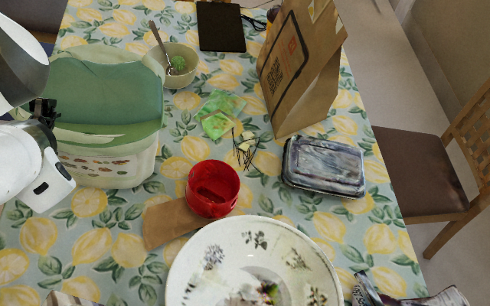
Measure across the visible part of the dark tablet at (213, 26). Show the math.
Real size: about 14.9 cm
Edge pixels: (197, 26), (242, 26)
Size in the image = 242 - 197 = 45 px
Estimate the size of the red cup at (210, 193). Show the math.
Real size: about 13.6 cm
Edge pixels: (205, 218), (219, 160)
Size in the image = sqrt((219 - 205)^2 + (218 - 160)^2) = 60 px
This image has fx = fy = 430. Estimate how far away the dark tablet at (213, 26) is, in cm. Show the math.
Depth = focal length * real size / size in the image = 430 * 14.9 / 45 = 142.4 cm
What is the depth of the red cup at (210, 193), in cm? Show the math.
Depth = focal length * real size / size in the image = 430 * 13.6 / 60 = 97.5 cm
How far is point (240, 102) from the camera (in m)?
1.183
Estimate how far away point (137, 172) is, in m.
0.925
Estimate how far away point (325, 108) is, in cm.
115.4
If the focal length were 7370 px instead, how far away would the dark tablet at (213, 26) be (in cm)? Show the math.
Depth = focal length * real size / size in the image = 7370 * 14.9 / 45 = 2440.3 cm
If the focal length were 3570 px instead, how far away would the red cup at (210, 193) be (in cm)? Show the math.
Depth = focal length * real size / size in the image = 3570 * 13.6 / 60 = 809.2 cm
